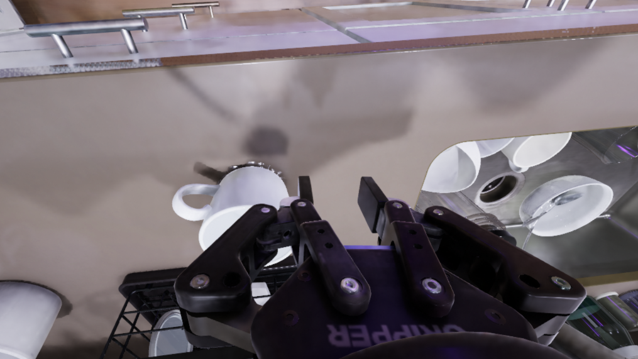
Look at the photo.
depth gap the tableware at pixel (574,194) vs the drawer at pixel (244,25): 148 mm.
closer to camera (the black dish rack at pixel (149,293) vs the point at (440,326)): The point at (440,326).
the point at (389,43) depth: 231 mm.
